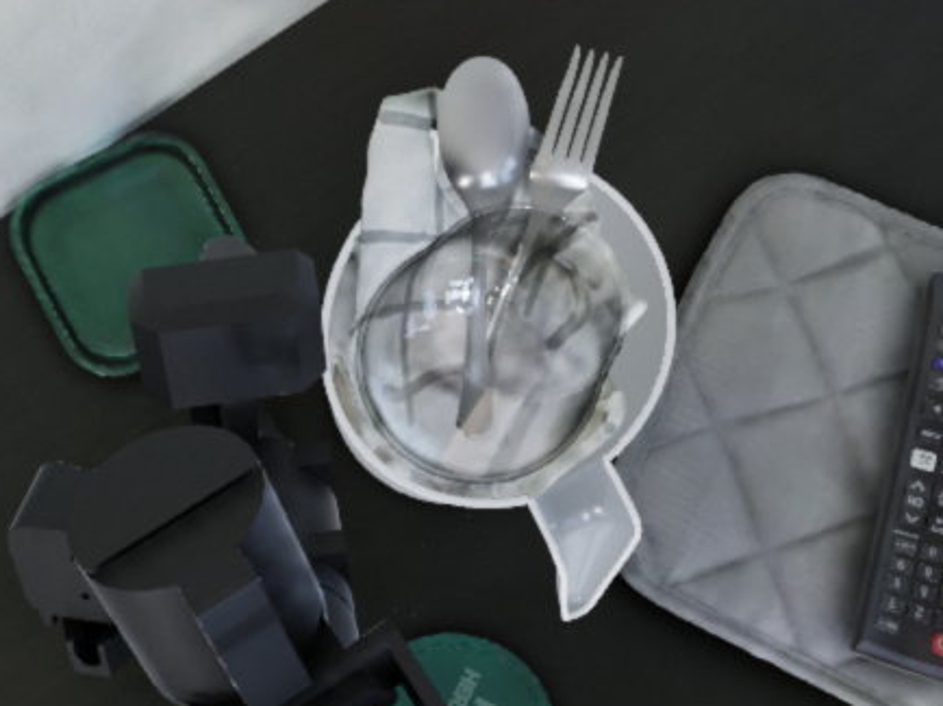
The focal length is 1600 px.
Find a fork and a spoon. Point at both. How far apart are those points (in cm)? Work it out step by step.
Fork: at (557, 187), depth ≈ 58.9 cm
Spoon: at (498, 148), depth ≈ 58.2 cm
Gap in the image plane ≈ 2.6 cm
Depth gap = 58.9 − 58.2 = 0.7 cm
Distance = √(gap in the image plane² + depth gap²) = √(2.6² + 0.7²) = 2.7 cm
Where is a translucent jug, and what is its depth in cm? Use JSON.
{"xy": [574, 509], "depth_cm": 58.6}
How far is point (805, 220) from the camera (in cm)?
71.1
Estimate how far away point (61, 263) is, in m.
0.692
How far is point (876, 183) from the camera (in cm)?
73.2
